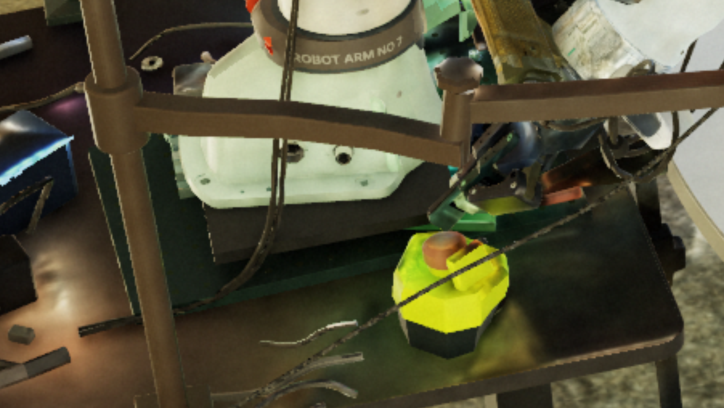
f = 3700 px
From this vantage point, how far off is point [622, 262]?
=> ~2.99 m
closest to cam between point [580, 114] and point [55, 293]?
=> point [580, 114]
Looking at this photo, what's the depth of point [580, 40]?
=> ~2.77 m
Is point [493, 172] at less than 2 m from the camera? Write 1 for yes and 0 for no.
=> 0
how far away is point [103, 98] from the camera in this shot
=> ~2.67 m
Estimate the distance between the camera and point [339, 320].
=> ~2.97 m
